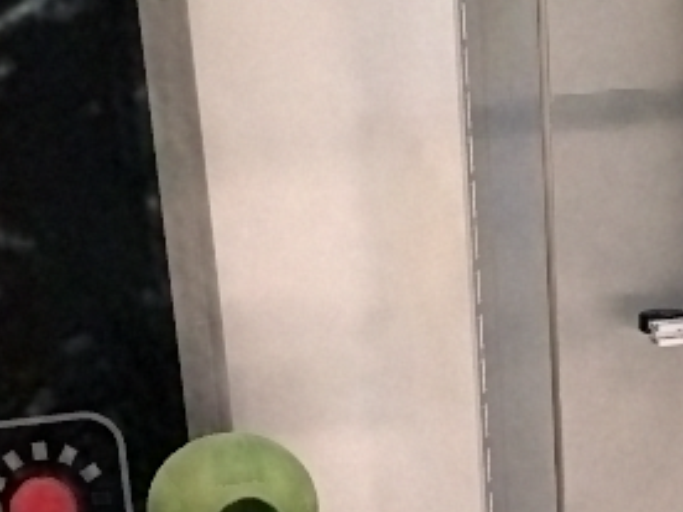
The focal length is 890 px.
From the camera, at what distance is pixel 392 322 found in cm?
15.6

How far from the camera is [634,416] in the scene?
2.937 ft

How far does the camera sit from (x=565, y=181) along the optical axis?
863 millimetres

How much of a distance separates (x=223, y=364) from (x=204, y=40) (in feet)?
0.18

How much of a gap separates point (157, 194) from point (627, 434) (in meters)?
0.83

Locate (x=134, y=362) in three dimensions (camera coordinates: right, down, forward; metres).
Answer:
(-0.035, 0.018, 0.147)

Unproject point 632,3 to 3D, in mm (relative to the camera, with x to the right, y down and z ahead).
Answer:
(256, -225, 853)

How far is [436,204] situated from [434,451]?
0.04m

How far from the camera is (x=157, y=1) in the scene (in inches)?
5.56

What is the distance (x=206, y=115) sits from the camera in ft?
0.49

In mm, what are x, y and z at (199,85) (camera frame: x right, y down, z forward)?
(-24, -28, 148)

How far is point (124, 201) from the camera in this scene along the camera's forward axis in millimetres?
144

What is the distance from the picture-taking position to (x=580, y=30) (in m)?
0.85

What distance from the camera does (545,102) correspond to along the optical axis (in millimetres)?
121

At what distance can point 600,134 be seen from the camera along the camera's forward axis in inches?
33.94
